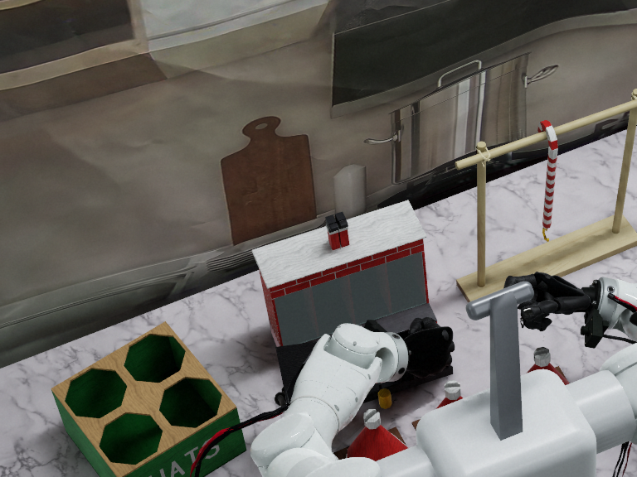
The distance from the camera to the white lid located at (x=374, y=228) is 3.12 metres.
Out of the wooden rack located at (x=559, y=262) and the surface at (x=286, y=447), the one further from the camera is the wooden rack located at (x=559, y=262).
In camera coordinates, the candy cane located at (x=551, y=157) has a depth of 3.06 metres.
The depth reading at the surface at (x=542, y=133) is 3.04 metres.
